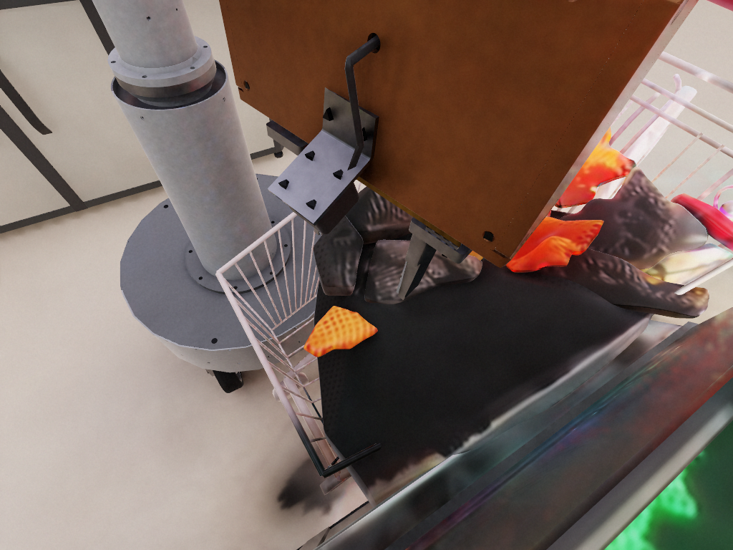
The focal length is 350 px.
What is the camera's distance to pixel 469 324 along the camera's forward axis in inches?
15.17

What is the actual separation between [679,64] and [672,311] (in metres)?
0.371

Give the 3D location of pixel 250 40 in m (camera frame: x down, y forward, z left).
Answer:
(-0.099, 0.148, 0.049)

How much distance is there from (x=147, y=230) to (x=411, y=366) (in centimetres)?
82.2

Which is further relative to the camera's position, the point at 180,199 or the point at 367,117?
the point at 180,199

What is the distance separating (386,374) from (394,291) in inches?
3.55

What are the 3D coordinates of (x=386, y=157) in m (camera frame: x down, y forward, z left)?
(-0.045, 0.134, -0.008)

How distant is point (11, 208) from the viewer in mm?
1173

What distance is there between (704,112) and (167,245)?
1042 millimetres

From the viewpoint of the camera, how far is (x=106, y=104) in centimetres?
108.9

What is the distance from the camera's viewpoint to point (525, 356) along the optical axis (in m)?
0.340

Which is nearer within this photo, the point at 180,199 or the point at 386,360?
the point at 386,360

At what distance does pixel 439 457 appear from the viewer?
30.5 cm

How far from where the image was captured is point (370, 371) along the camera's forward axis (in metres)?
0.391

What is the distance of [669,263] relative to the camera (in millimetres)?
465

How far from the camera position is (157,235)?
2.884ft

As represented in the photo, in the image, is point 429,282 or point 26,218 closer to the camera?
point 429,282
